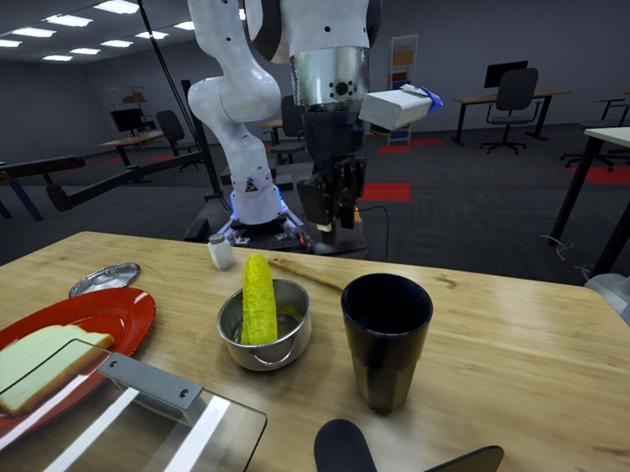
In this picture, how far from the camera is the white shaker at [224, 251]? Looks like 516 millimeters.
So how far is the wooden slotted spatula at [316, 274] from the black cup at [381, 326]? My estimate is 199 millimeters.
Can you tell how far the wooden slotted spatula at [316, 274] is from the camera? The camera is 463 millimeters from the wooden slotted spatula at [316, 274].
The spot at [533, 312] closer than the black cup at [381, 326]? no
What's the distance from my viewpoint to the spot at [270, 444]? About 249 millimeters.
